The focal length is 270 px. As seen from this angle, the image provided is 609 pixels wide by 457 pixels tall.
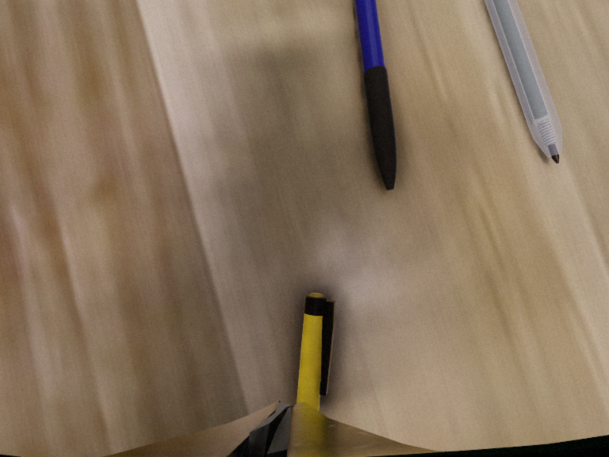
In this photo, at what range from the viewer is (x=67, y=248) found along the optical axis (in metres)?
0.121

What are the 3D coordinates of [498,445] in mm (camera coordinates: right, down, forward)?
(86, 97, 118)

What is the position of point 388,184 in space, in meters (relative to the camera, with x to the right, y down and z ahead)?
(0.038, -0.020, 0.118)

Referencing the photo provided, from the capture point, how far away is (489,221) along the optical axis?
12.5cm

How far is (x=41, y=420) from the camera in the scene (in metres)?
0.115

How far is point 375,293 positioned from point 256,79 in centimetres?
11.6

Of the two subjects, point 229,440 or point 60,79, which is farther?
point 60,79

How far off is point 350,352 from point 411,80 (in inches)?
5.21

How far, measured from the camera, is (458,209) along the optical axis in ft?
0.412

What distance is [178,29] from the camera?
0.423ft

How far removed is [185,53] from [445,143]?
133 mm

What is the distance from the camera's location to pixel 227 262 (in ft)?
0.399

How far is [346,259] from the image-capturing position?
123 millimetres

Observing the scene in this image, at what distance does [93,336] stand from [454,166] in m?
0.183

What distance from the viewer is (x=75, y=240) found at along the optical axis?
121 millimetres

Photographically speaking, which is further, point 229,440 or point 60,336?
point 60,336
